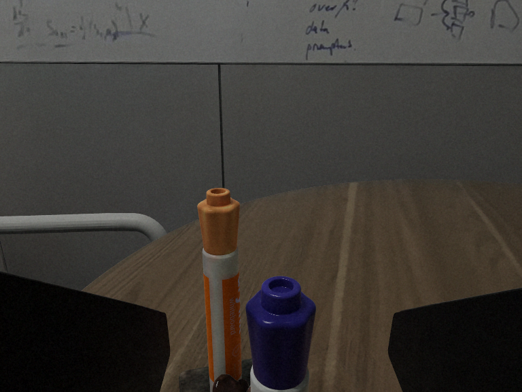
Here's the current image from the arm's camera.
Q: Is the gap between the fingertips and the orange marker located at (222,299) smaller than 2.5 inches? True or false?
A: false
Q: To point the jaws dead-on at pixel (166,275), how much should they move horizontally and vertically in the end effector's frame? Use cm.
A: left by 9.7 centimetres; down by 15.9 centimetres
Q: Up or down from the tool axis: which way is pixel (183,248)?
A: down
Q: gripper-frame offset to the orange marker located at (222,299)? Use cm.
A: left by 2.3 centimetres; down by 5.7 centimetres; forward by 8.7 centimetres
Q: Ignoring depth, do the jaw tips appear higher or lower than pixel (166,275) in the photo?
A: lower
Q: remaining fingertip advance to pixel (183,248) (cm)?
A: 32.0 centimetres
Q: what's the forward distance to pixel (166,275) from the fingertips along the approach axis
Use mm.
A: 261 millimetres
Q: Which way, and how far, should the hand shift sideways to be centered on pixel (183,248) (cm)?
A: left by 9.1 centimetres
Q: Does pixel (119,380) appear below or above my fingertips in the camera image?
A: below
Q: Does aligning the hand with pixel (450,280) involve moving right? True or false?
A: true
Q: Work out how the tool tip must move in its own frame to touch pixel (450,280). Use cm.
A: right by 17.8 centimetres; down by 15.8 centimetres; forward by 25.2 centimetres
